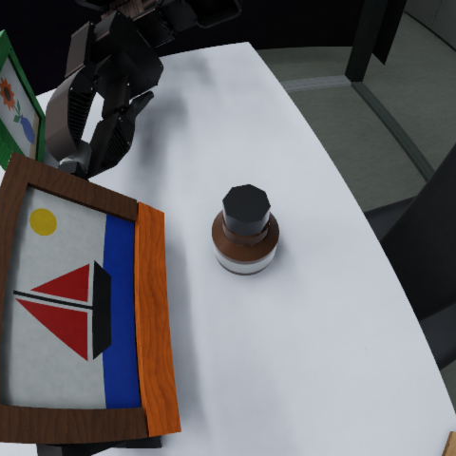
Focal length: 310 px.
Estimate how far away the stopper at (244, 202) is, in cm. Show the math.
Physical span: about 3.4 cm
Edges: (241, 185), (251, 234)
Span in the image = sqrt((251 - 241)^2 + (234 - 185)^2) = 50 px
Distance = focal length * physical span / span in the image = 310 * 3.4 / 50 = 21.1 cm
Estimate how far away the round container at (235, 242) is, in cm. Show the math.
Physical span: about 4.8 cm
Edges: (212, 241), (277, 245)
Span in the image = sqrt((277 - 212)^2 + (245 - 241)^2) = 65 px
Distance = focal length * physical span / span in the image = 310 * 4.8 / 65 = 22.9 cm
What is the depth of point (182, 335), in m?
0.225
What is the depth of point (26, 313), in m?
0.124
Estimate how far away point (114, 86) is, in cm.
24.6
